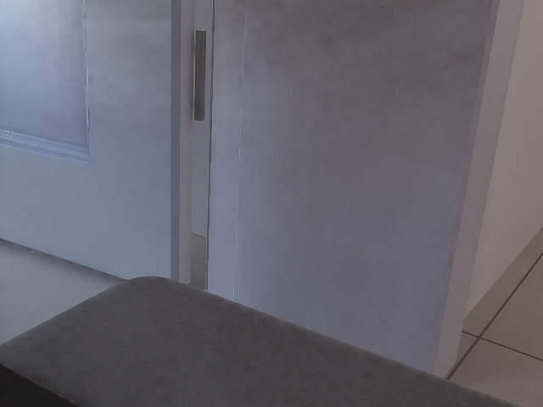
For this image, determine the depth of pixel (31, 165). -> 0.786 meters
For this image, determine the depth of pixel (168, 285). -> 0.345 meters
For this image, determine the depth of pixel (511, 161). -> 0.744 meters
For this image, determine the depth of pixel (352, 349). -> 0.297 meters
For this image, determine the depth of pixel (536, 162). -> 0.877 meters
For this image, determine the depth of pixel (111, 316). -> 0.308 meters
